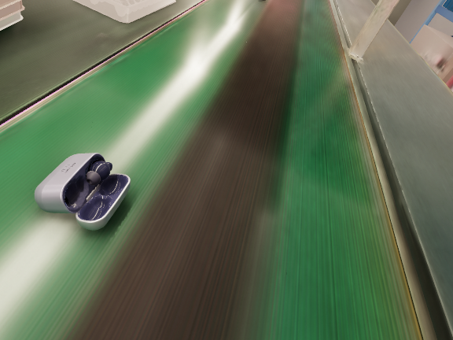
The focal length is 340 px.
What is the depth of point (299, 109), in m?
0.555
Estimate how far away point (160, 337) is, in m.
0.212
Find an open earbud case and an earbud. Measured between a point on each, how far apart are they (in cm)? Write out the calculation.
Open earbud case: pixel (68, 180), depth ≈ 23.8 cm
Earbud: pixel (101, 173), depth ≈ 26.3 cm
Difference in the image plane ≈ 1.7 cm
Depth difference = 26.3 - 23.8 = 2.5 cm
Total distance = √(difference in the image plane² + depth difference²) = √(1.7² + 2.5²) = 3.0 cm
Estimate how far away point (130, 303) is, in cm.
22.2
